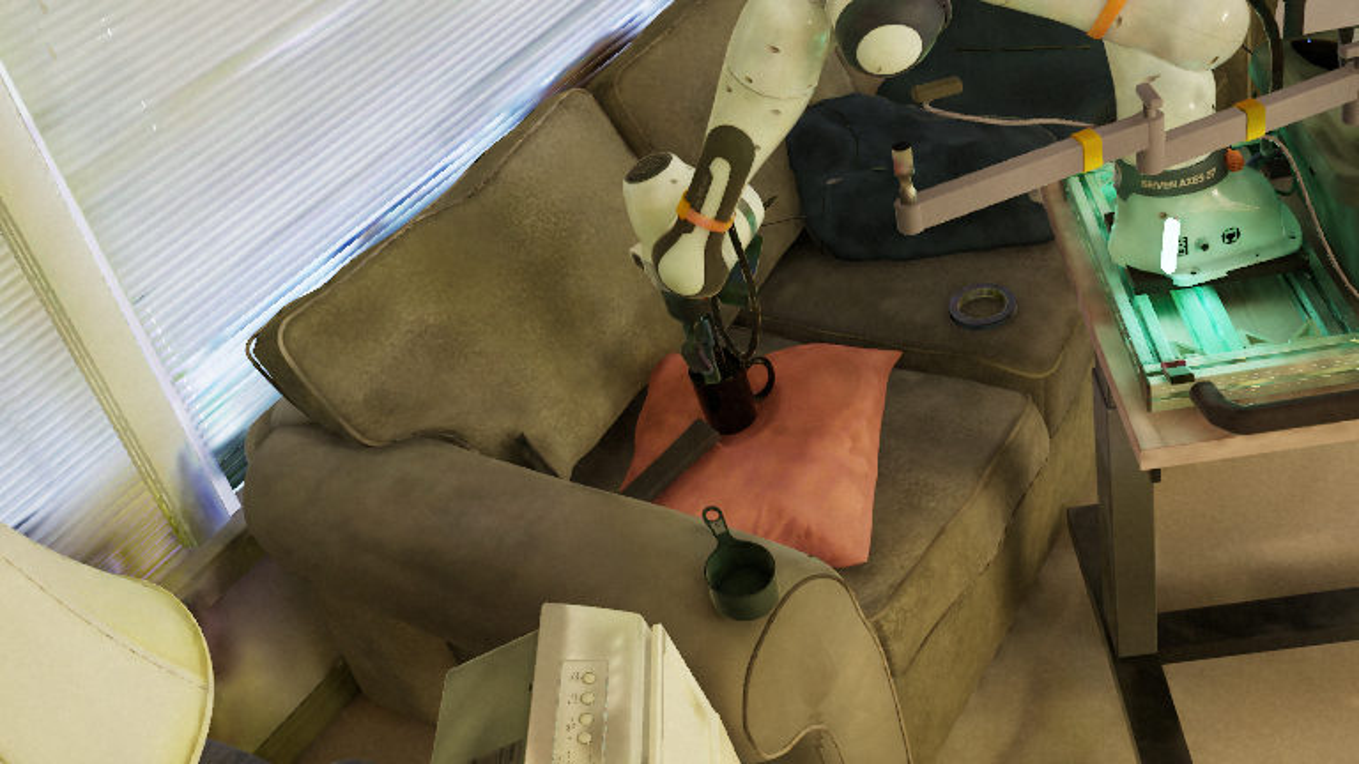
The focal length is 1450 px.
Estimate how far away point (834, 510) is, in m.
2.021
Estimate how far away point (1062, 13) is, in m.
1.557
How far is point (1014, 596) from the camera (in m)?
2.371
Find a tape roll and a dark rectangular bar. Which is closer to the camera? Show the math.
Tape roll: pixel (956, 303), depth ≈ 240.2 cm
Dark rectangular bar: pixel (676, 458), depth ≈ 209.8 cm
Depths: 209.8 < 240.2
Closer to the camera: dark rectangular bar
